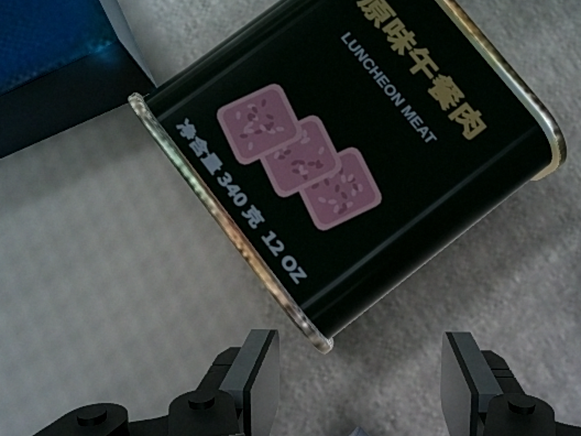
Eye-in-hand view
From the viewpoint of this photo, the spot at (74,110) is 19.7 cm away.
In the photo, the spot at (244,239) is found to the left of the gripper.
The TCP, moving up or down in the tool frame to center on the spot at (244,239), needs to go 3.3 cm up.
